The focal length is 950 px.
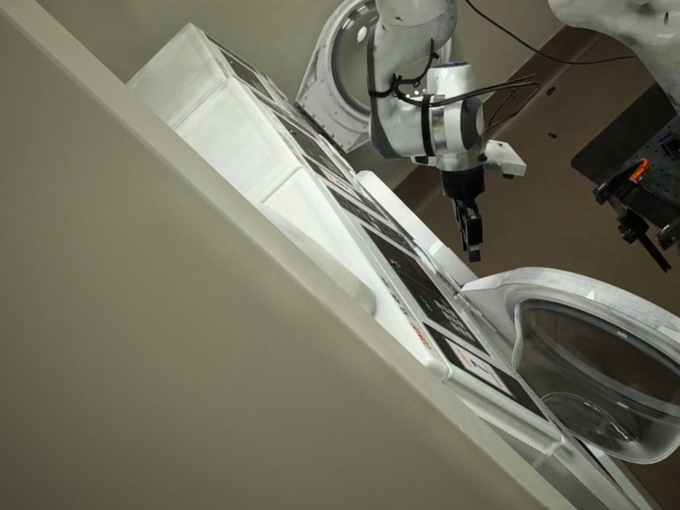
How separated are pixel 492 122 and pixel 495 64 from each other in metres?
0.218

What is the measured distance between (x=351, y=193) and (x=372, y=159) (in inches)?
63.53

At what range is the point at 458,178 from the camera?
1632mm

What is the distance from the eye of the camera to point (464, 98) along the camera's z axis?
1475 millimetres

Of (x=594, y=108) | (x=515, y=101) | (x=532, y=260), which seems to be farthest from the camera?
(x=515, y=101)

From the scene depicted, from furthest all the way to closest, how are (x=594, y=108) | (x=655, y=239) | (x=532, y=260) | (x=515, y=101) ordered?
(x=515, y=101) > (x=594, y=108) > (x=532, y=260) > (x=655, y=239)

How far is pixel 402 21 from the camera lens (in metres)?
1.305

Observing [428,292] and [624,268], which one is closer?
[428,292]

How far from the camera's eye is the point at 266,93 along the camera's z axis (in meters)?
2.650

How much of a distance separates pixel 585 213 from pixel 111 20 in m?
1.609

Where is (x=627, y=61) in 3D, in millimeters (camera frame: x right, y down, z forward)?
(1002, -676, 3320)

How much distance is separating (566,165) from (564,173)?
0.040 m

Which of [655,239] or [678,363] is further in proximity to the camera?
[655,239]

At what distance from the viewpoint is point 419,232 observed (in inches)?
81.73

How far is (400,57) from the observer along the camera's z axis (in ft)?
4.500

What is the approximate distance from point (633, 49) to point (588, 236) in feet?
4.796

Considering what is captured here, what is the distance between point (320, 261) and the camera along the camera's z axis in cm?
122.6

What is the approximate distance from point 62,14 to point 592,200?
1.749 m

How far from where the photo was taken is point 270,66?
3.223 m

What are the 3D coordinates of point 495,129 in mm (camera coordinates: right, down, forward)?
(585, -472, 3572)

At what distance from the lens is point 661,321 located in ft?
4.870

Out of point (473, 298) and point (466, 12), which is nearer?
point (473, 298)

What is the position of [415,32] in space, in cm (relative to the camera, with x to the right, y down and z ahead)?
(10.4, -30.8, 131.8)
